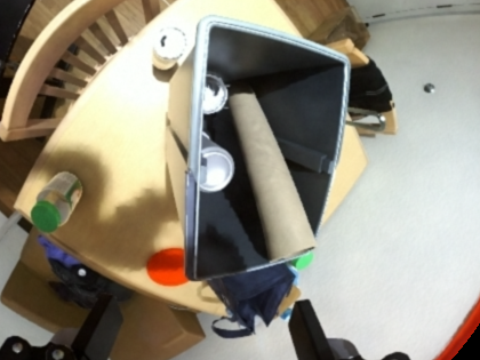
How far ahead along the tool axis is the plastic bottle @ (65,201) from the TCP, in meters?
0.237 m from the fingertips.
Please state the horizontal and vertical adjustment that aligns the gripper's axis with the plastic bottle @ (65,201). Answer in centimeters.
The gripper should go 28.5 cm to the left and 5.4 cm down.
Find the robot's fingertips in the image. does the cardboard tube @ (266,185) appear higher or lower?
In the image, the cardboard tube @ (266,185) appears higher than the robot's fingertips.
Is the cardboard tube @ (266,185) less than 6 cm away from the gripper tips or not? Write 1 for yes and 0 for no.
0
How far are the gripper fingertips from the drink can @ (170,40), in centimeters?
My estimate: 34.0 cm.
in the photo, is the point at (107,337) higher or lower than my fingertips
The point at (107,337) is lower in the photo.
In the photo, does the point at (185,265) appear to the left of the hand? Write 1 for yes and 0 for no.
1
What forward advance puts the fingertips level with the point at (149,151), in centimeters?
The point at (149,151) is 39.4 cm ahead.
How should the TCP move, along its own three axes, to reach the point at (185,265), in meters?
The fingertips will meet the point at (185,265) after a gripper-frame move of 0.021 m to the left, 0.033 m down and 0.072 m forward.
